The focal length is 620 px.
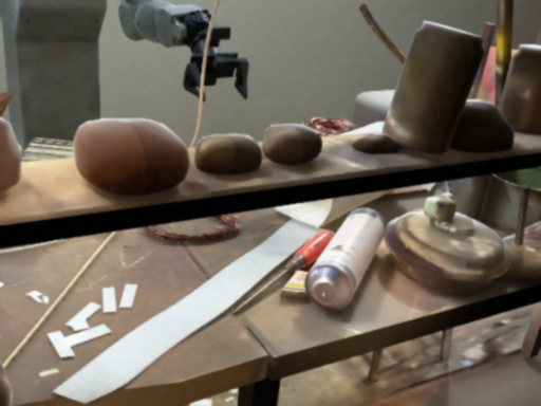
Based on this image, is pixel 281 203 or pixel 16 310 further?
pixel 16 310

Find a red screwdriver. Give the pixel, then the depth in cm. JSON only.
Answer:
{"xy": [306, 258], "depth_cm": 90.4}

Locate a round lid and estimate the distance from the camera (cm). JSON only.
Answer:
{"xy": [454, 260], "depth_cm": 86.3}

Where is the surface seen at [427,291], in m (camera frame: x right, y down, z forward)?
(0.227, 0.127, 0.890)

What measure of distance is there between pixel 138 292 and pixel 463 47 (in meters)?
0.501

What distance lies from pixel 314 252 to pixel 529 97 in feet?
1.202

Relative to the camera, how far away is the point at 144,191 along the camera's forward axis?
538 mm

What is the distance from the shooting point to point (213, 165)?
0.598 metres

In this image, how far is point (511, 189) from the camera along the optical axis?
1.082 meters

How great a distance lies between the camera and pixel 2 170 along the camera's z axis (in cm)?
49.3

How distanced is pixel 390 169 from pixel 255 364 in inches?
10.73

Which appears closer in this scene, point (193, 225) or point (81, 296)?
point (81, 296)

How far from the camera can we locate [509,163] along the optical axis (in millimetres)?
756

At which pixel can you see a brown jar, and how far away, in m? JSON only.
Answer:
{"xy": [413, 126], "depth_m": 0.702}

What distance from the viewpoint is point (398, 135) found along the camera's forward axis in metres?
0.714

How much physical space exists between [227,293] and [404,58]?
1.336 ft

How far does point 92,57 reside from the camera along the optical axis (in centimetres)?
144.3

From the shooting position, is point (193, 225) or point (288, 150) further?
point (193, 225)

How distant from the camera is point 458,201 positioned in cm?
108.0

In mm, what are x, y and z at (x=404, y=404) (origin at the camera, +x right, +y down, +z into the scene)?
(405, 610, 1865)

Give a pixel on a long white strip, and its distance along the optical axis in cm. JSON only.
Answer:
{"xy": [178, 320], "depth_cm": 76.1}

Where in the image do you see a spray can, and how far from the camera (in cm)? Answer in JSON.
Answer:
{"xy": [344, 247], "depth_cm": 84.4}
